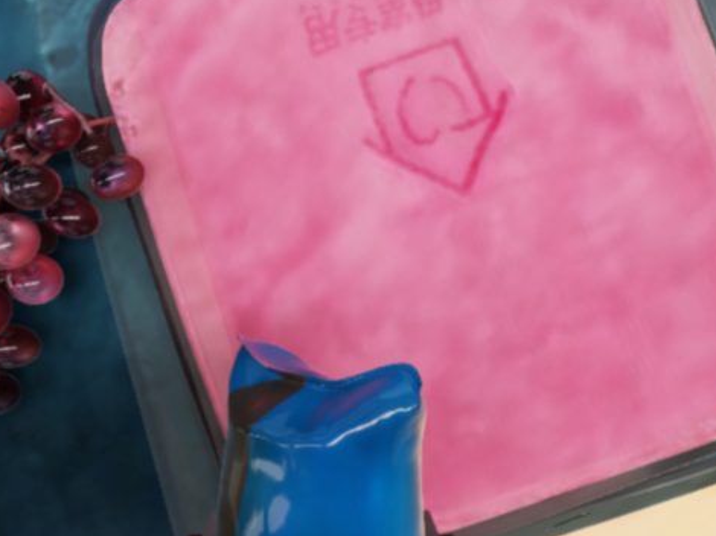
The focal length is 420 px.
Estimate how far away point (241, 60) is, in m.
0.193
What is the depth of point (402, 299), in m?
0.191
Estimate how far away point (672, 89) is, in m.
0.195
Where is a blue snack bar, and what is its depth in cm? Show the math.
Location: (358, 524)
Endpoints: (216, 515), (423, 520)
Size in the image = √((423 − 216)² + (520 − 515)²) = 207 px
Actual size ≈ 4.2 cm
Depth = focal length × actual size / size in the image = 420 × 4.2 / 207 = 8.5 cm
